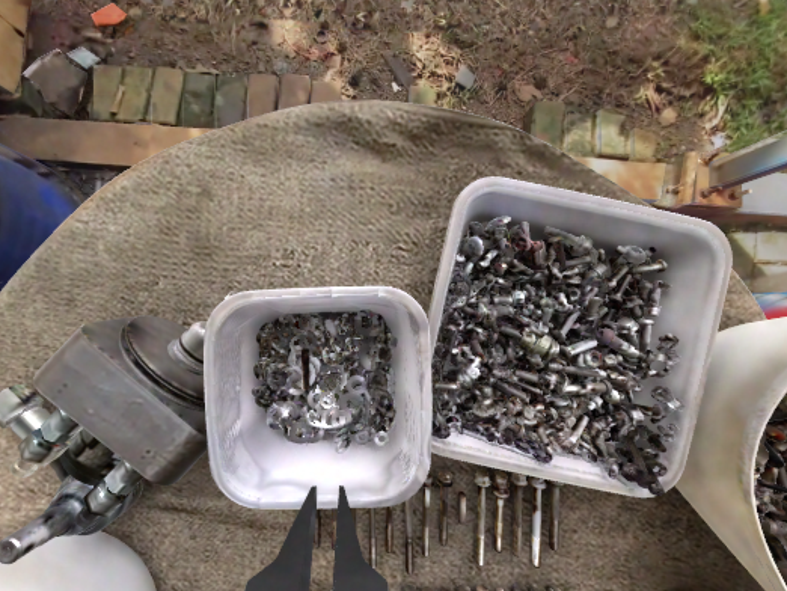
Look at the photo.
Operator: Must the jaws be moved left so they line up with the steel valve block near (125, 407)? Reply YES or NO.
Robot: YES
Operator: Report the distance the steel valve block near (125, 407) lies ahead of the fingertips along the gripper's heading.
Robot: About 3.3 centimeters along the axis.
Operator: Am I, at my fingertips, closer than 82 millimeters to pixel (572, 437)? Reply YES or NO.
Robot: NO
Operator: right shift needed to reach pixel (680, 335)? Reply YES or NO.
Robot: YES
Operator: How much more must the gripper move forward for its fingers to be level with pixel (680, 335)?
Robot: Looks like 7.4 centimeters.
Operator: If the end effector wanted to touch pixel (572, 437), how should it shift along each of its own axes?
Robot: It's 13.3 centimeters to the right, 2.9 centimeters down and 6.3 centimeters forward in the gripper's frame.
